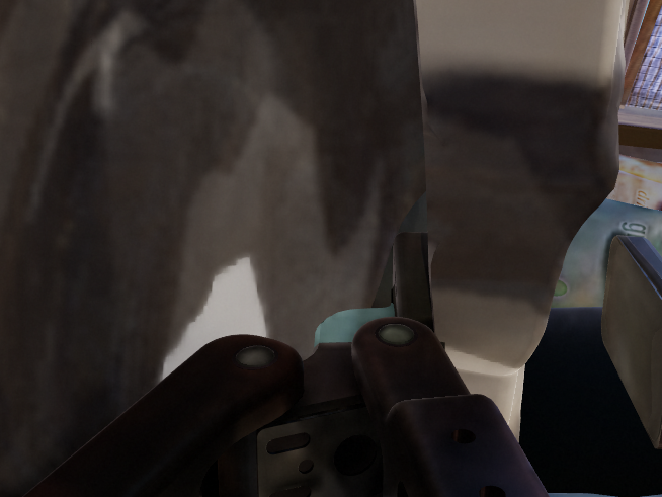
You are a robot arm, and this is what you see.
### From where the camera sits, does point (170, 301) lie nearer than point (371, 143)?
Yes

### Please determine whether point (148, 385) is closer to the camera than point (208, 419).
No

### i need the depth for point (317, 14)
17.0 centimetres from the camera.

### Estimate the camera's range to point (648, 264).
Point (648, 264) sits about 14.6 centimetres away.

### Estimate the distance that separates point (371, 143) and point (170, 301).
It's about 10.0 centimetres.

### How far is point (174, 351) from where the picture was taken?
Its depth is about 13.9 centimetres.

